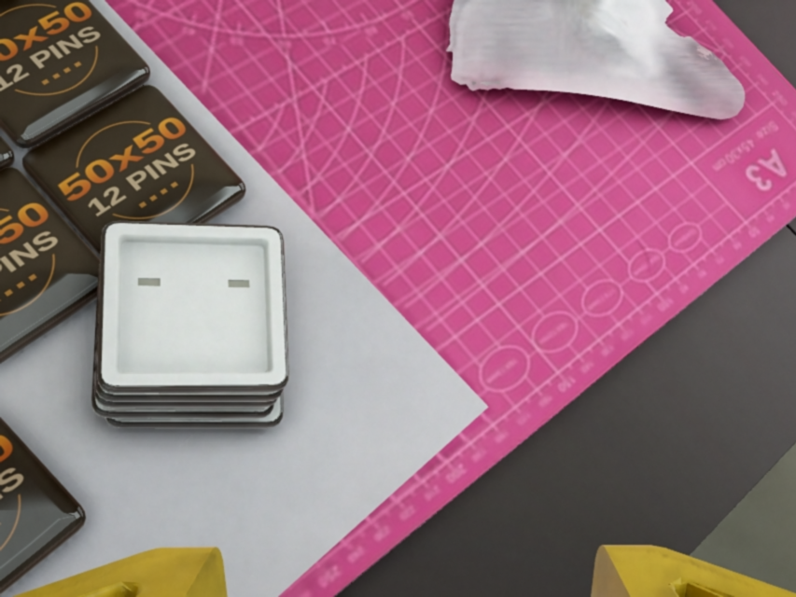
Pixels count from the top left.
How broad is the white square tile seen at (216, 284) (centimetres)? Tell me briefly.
Something like 5.0 centimetres.
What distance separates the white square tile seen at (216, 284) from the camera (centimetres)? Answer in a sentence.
Its depth is about 32.4 centimetres.
